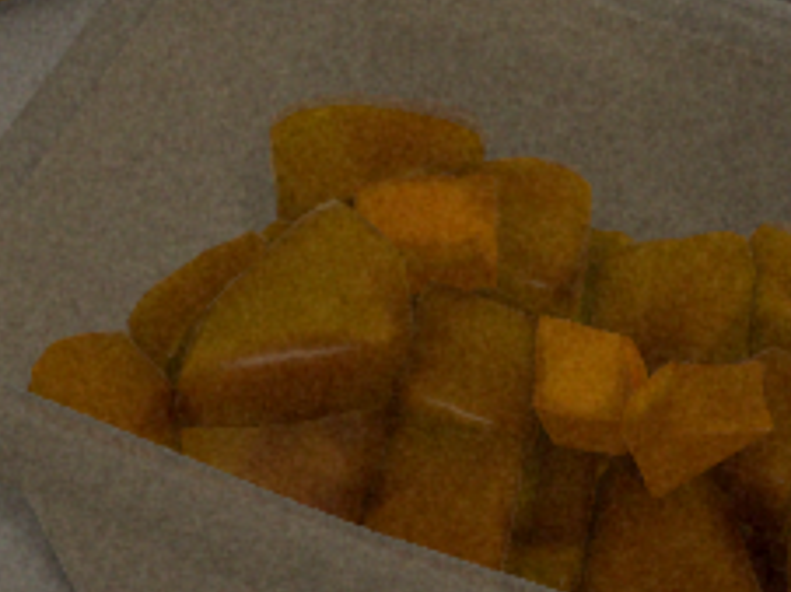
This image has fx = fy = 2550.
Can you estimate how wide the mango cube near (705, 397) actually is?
Approximately 0.017 m.

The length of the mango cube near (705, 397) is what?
I'd guess 0.024 m.

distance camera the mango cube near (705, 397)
The mango cube near (705, 397) sits about 0.405 m away.

